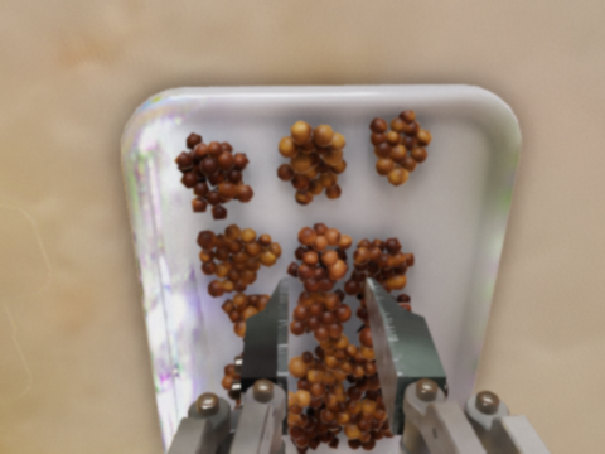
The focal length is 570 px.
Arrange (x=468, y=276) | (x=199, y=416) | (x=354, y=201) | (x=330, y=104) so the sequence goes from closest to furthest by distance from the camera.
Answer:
(x=199, y=416), (x=330, y=104), (x=354, y=201), (x=468, y=276)

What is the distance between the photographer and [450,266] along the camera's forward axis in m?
0.237

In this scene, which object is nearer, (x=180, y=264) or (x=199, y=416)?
(x=199, y=416)

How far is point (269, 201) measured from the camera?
0.710 feet

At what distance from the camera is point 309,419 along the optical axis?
26.0 cm

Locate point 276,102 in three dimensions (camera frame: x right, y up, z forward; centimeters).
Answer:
(-0.9, 4.2, 19.5)

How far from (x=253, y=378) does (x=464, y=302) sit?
0.131 metres

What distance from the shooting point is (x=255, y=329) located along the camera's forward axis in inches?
6.37

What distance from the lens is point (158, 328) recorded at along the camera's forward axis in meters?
0.235

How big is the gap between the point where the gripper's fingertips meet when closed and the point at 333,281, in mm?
24

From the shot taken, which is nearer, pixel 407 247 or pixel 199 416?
pixel 199 416

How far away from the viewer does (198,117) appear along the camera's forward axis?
7.82 inches

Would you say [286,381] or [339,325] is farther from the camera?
[339,325]

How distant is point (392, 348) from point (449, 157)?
89 millimetres

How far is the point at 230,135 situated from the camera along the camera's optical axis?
20.3 cm

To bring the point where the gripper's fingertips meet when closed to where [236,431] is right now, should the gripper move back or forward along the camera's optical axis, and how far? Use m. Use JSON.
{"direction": "back", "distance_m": 0.085}

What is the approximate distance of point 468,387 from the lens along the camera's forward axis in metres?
0.264

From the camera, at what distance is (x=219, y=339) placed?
0.244m

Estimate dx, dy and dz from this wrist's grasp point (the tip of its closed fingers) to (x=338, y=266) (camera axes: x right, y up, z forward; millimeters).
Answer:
(5, 5, 19)

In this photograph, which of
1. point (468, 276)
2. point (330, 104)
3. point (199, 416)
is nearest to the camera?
point (199, 416)

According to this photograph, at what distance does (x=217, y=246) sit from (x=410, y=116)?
85mm

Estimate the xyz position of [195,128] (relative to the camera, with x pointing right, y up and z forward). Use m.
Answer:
(-0.038, 0.035, 0.201)

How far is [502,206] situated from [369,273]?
2.24 inches

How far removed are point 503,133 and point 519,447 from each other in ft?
0.412

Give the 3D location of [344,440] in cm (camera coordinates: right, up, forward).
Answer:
(2.0, -10.4, 27.8)

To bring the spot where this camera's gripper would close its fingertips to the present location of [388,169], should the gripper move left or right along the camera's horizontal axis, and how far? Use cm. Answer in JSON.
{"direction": "right", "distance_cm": 2.2}

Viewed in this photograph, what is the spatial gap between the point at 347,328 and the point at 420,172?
0.248ft
